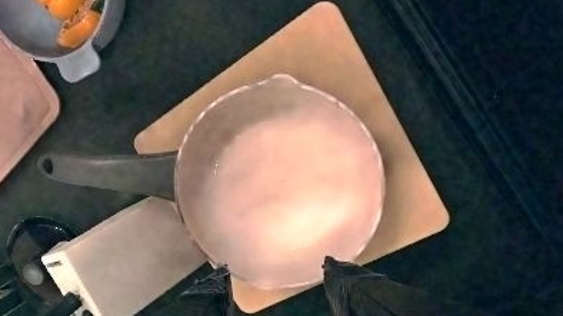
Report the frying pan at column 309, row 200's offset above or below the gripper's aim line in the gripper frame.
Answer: 1.0 cm down
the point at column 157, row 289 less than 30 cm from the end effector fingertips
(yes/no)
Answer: yes
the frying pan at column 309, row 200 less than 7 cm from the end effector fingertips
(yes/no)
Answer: no
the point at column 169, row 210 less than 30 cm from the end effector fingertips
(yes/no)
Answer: yes
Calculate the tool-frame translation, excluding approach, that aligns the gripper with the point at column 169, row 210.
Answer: 7.0 cm left, then 5.5 cm down
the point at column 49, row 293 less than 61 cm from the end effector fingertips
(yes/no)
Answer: yes
